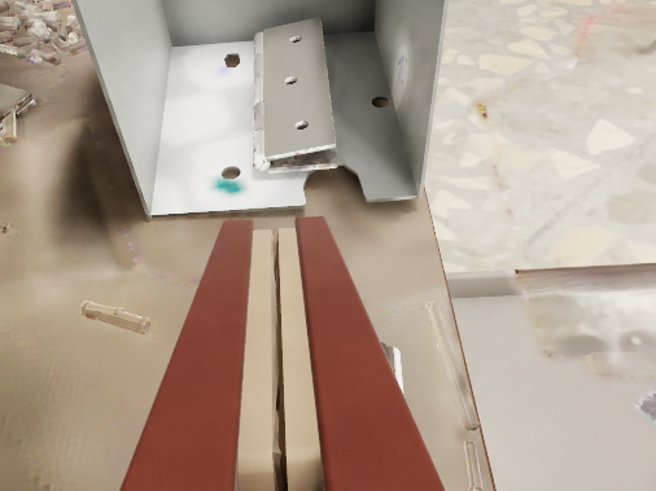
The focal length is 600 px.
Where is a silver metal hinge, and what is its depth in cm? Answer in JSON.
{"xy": [297, 60], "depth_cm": 16.0}
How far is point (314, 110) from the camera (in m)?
0.145
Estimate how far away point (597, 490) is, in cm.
26.6
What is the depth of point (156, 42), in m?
0.160
